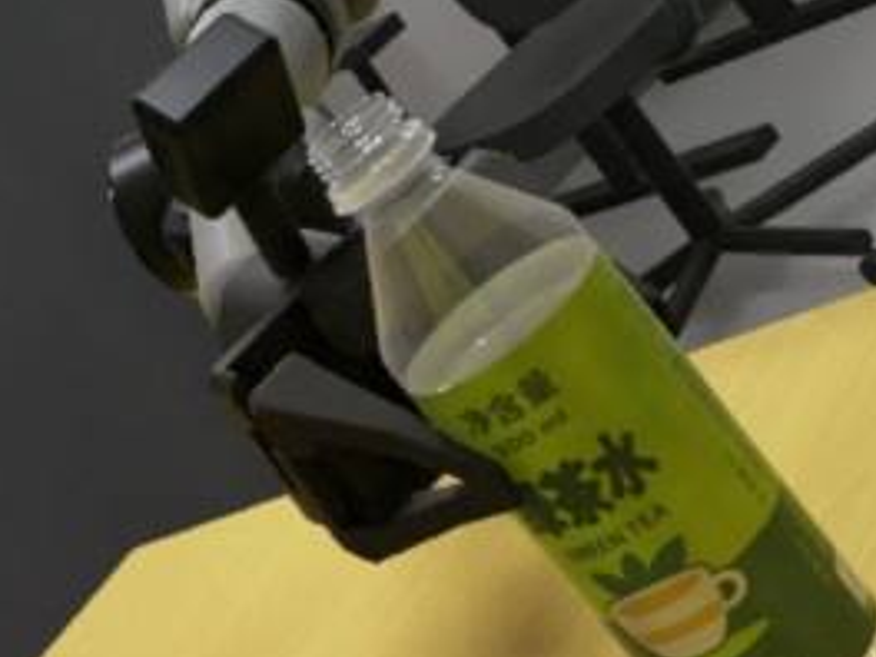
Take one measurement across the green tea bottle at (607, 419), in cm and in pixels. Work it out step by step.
Actual size ≈ 5.6 cm
Edges: (521, 491), (685, 355)
Apparent size = √((685 − 521)² + (491 − 355)²) = 213 px
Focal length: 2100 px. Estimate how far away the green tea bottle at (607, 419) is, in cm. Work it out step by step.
Depth = focal length × actual size ÷ apparent size = 2100 × 5.6 ÷ 213 = 55.2 cm
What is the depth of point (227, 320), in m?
0.652
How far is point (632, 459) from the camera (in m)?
0.536
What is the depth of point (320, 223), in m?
0.700
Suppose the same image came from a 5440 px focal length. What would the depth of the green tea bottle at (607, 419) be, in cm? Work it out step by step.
Depth = focal length × actual size ÷ apparent size = 5440 × 5.6 ÷ 213 = 143.0 cm
